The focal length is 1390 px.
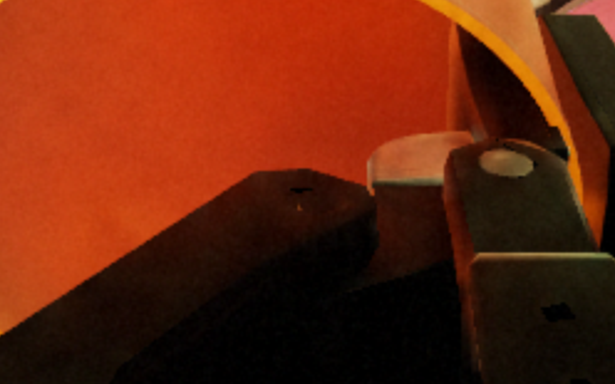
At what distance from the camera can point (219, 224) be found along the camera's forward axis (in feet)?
0.39

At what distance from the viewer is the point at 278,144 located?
0.21 meters

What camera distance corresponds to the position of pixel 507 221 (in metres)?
0.12

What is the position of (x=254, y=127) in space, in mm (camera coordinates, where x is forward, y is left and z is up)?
(211, 8, 10)

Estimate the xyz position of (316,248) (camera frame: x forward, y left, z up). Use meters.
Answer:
(0.115, -0.001, -0.005)

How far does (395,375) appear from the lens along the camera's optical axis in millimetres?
126

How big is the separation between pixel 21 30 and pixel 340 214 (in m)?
0.09

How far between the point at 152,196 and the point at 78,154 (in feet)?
0.04

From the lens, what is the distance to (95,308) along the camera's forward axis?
10.6 centimetres

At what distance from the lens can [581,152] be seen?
5.78 inches

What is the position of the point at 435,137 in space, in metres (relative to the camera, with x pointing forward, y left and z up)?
(0.143, -0.013, 0.006)

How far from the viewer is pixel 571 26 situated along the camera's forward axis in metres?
0.16

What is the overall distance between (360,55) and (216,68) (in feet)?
0.07

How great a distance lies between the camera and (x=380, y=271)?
12.1 centimetres

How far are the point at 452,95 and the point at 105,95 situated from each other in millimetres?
59

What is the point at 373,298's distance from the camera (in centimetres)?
12.0
